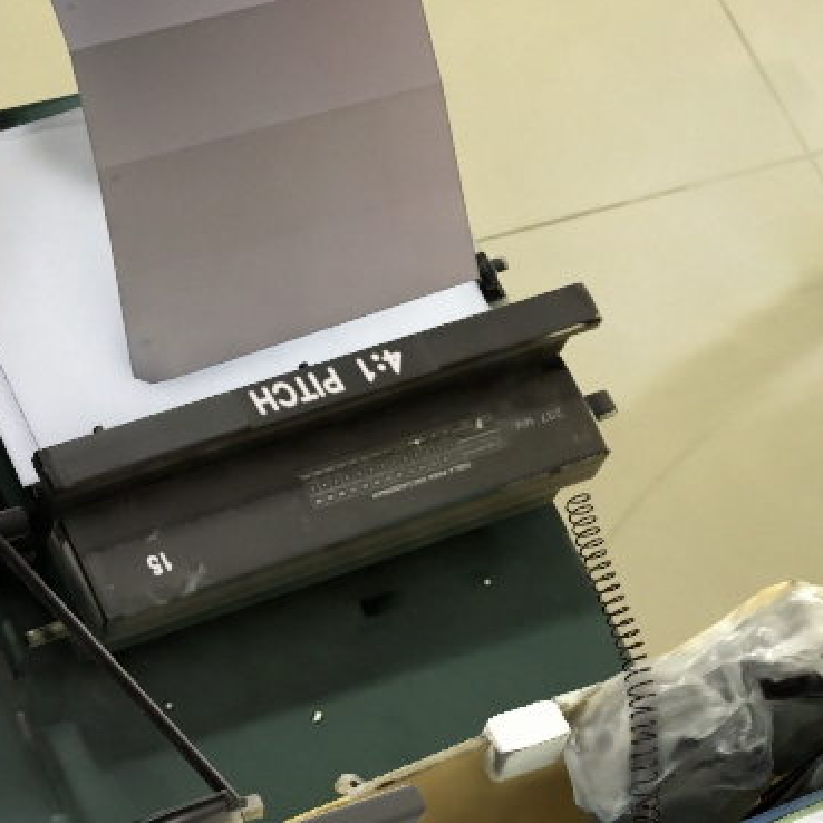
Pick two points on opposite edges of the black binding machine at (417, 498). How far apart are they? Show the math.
Actual size ≈ 36.9 cm
Edge pixels: (95, 660), (613, 400)
Size in pixels = sqrt((613 - 95)^2 + (660 - 400)^2) = 580 px
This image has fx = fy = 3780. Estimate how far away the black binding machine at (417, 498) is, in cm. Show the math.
Distance from the camera = focal length * actual size / size in pixels = 3780 * 36.9 / 580 = 240.5 cm
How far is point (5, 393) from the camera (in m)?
2.265
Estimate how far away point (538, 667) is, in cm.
237.1
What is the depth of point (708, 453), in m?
3.409
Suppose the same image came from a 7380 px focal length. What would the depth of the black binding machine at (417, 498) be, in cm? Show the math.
Distance from the camera = focal length * actual size / size in pixels = 7380 * 36.9 / 580 = 469.5 cm
